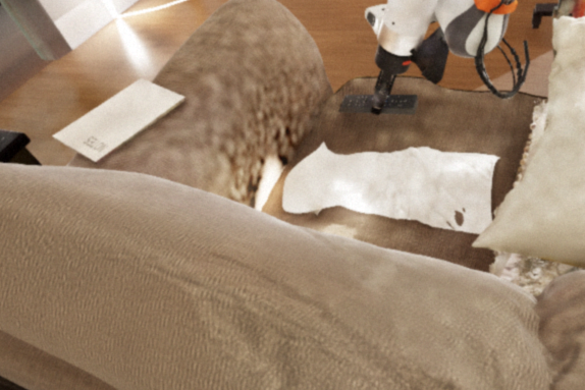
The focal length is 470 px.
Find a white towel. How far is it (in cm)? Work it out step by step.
Location: (367, 178)
Opposite edges: (290, 171), (491, 194)
Size in pixels = √((491 − 290)² + (194 − 171)²) = 202 px
Actual size ≈ 40.2 cm
Distance = focal length × actual size / size in pixels = 470 × 40.2 / 202 = 93.5 cm
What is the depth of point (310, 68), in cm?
107.5
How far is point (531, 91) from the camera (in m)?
1.779
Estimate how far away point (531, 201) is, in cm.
58.2
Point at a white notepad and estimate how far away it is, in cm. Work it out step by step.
Location: (105, 126)
Opposite edges: (73, 150), (167, 89)
Size in pixels = √((167 − 73)² + (150 − 89)²) = 112 px
Actual size ≈ 19.0 cm
Distance = focal length × actual size / size in pixels = 470 × 19.0 / 112 = 79.7 cm
